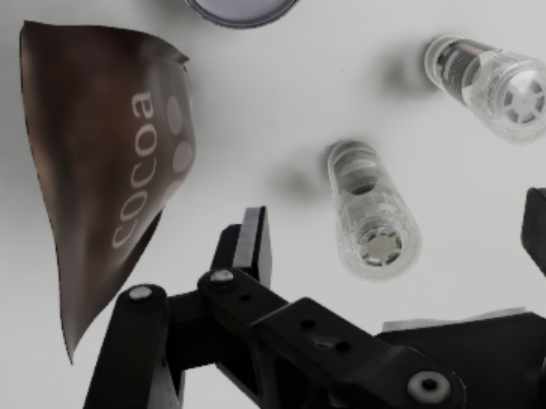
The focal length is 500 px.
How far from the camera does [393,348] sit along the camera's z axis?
79 mm

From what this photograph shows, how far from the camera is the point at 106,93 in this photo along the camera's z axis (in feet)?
0.740

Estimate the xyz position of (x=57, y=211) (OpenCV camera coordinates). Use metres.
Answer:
(-0.091, 0.004, 0.198)

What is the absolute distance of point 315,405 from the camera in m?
0.079

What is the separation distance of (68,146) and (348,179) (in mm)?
174

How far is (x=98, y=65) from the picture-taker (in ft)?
0.730

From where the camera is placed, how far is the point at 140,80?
0.246 metres

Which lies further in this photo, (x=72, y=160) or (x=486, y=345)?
(x=72, y=160)

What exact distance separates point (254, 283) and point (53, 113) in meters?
0.140

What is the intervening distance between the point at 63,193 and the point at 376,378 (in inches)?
6.77

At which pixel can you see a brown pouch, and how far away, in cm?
(100,145), 22.5 cm

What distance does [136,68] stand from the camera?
24.5cm

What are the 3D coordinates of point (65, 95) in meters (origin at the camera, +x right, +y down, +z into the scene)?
(-0.094, -0.047, 0.206)

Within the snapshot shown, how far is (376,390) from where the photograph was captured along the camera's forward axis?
6.9 cm

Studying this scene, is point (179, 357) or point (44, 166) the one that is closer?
point (179, 357)

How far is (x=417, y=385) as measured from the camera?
0.067 m

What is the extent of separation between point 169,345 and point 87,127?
14.2cm

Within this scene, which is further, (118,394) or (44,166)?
(44,166)
